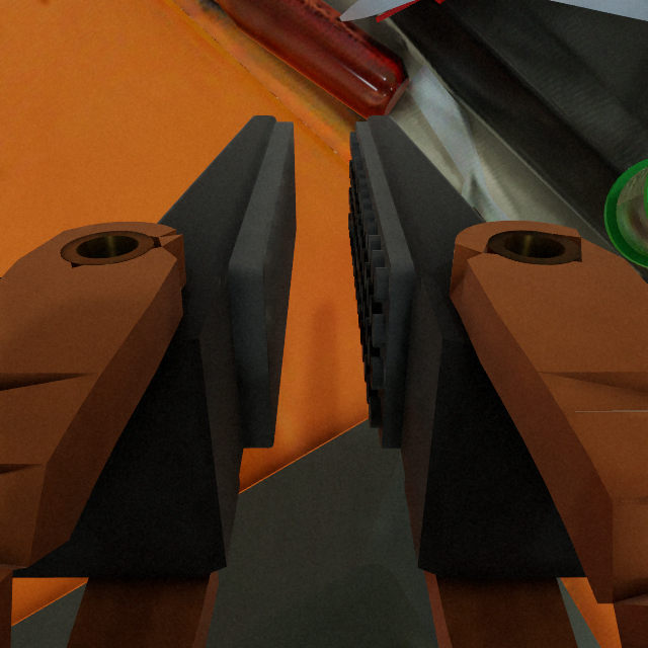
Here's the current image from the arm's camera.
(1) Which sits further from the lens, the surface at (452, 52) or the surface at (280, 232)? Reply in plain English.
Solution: Of the pair the surface at (280, 232) and the surface at (452, 52), the one farther out is the surface at (452, 52).
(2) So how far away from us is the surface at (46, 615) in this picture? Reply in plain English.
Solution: From where the picture was taken, the surface at (46, 615) is about 0.194 meters away.
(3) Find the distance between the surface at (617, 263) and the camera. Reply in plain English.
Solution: In camera coordinates, the surface at (617, 263) has a depth of 0.038 meters.
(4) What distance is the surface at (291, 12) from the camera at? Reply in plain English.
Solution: Measured from the camera, the surface at (291, 12) is 0.209 meters away.
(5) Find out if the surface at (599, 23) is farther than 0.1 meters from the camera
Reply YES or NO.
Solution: YES
